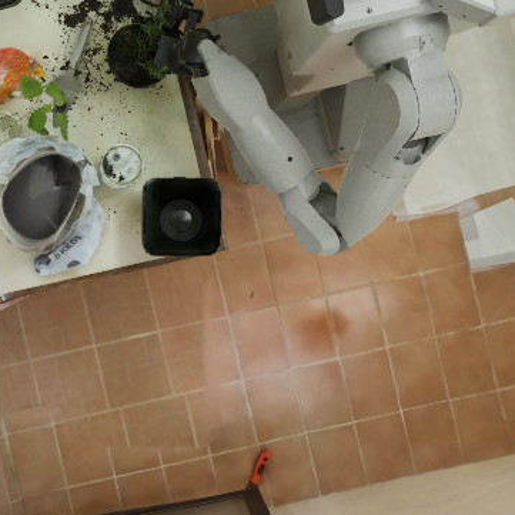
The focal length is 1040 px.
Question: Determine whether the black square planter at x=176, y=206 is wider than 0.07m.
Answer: yes

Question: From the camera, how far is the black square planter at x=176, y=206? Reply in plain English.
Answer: The depth of the black square planter at x=176, y=206 is 2.34m.

